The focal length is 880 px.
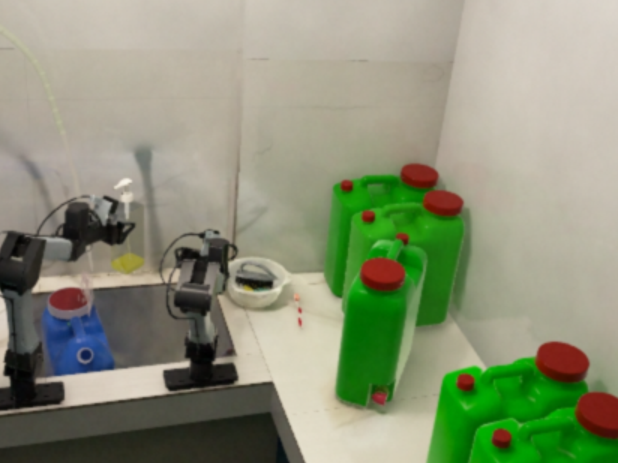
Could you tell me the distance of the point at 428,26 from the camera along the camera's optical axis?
2.615 metres

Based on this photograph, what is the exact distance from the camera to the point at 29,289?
2.158 meters

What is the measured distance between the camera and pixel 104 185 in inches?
106.69

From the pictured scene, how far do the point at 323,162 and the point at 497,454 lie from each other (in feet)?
4.071

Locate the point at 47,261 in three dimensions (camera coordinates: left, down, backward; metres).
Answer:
(0.821, 0.094, -2.792)

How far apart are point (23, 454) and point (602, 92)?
5.818 ft

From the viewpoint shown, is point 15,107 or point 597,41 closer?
point 597,41

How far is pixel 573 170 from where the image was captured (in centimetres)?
210.2

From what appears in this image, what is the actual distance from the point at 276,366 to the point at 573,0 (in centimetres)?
126.9

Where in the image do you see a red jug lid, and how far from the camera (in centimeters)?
(60, 301), 264.8 centimeters

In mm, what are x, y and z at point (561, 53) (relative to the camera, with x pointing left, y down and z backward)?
(-615, -435, -2121)

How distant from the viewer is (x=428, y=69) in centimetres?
268.8

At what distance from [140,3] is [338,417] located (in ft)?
4.141

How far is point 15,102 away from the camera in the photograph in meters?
2.510

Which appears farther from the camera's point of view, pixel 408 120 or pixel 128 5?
pixel 408 120

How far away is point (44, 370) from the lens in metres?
2.882

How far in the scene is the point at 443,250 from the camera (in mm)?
2609
